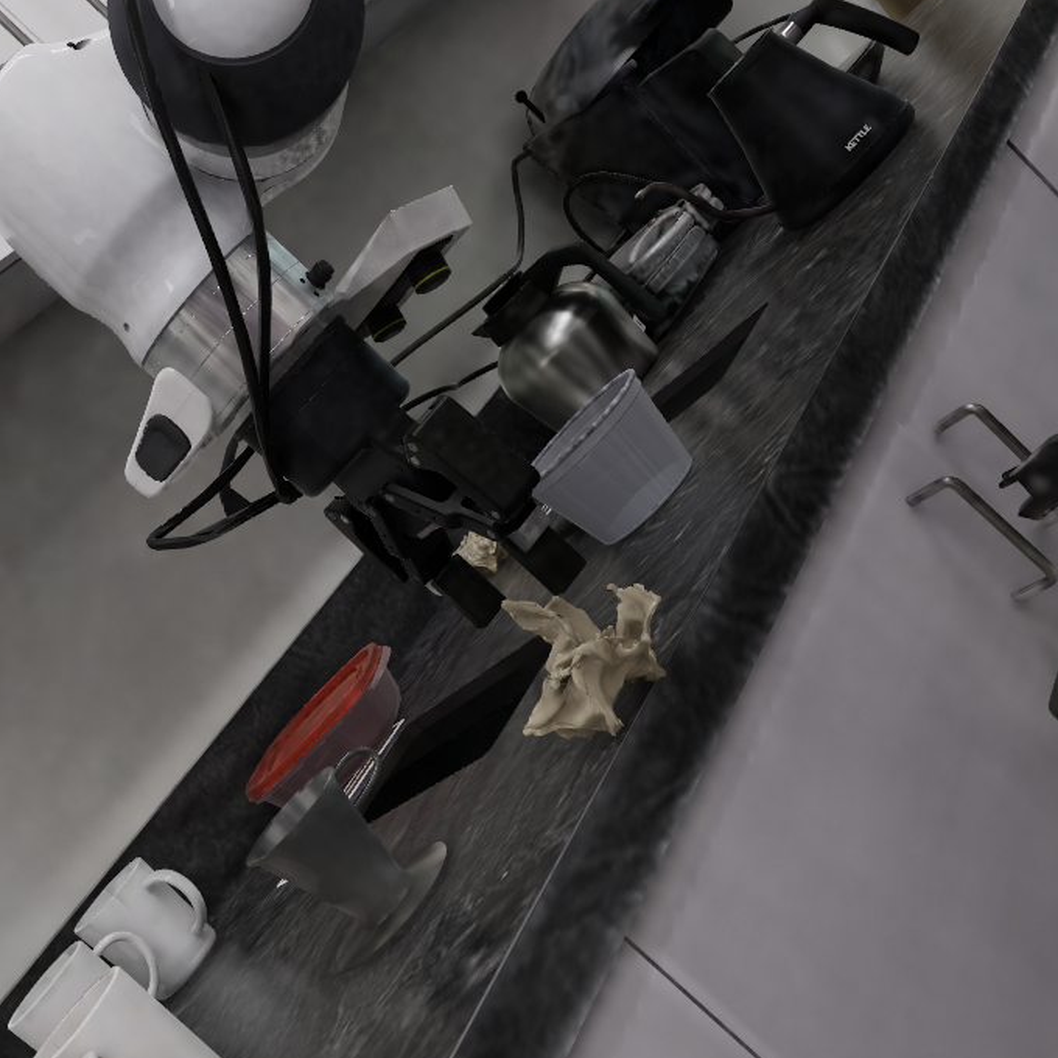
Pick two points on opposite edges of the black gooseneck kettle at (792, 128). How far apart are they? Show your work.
Physical size ≈ 16.3 cm
Edges: (726, 71), (858, 186)
Size in pixels = √((858 − 726)² + (186 − 71)²) = 175 px
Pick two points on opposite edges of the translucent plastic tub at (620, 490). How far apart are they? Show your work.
Physical size ≈ 9.8 cm
Edges: (561, 515), (661, 415)
Size in pixels = √((661 − 561)² + (515 − 415)²) = 141 px
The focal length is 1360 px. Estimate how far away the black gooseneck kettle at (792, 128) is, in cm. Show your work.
Depth = focal length × physical size / size in pixels = 1360 × 16.3 / 175 = 126.7 cm
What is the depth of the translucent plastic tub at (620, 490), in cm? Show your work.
Depth = focal length × physical size / size in pixels = 1360 × 9.8 / 141 = 94.5 cm
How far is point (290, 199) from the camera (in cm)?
160.0
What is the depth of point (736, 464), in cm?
87.2
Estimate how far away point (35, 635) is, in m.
1.228
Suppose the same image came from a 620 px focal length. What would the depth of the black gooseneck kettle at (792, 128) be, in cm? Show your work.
Depth = focal length × physical size / size in pixels = 620 × 16.3 / 175 = 57.7 cm
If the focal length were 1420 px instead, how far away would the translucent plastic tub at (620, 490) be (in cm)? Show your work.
Depth = focal length × physical size / size in pixels = 1420 × 9.8 / 141 = 98.7 cm
